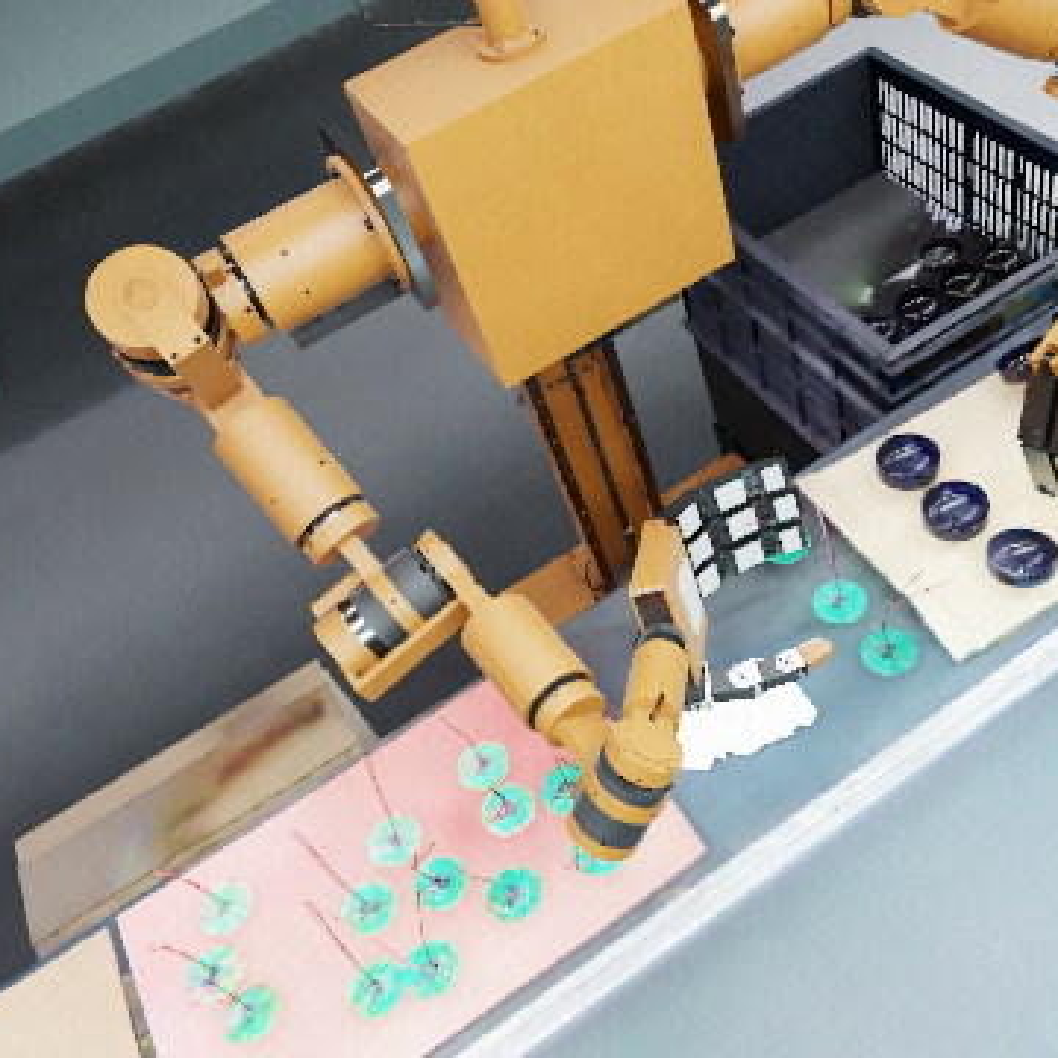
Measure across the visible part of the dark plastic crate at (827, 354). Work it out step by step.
Physical span ~ 62.4 cm
Opposite edges: (699, 343), (1027, 126)
Apparent span = sqrt((1027 - 699)**2 + (343 - 126)**2) = 393 px
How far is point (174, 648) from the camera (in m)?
2.53
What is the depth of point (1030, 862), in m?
1.06
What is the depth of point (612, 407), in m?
1.69
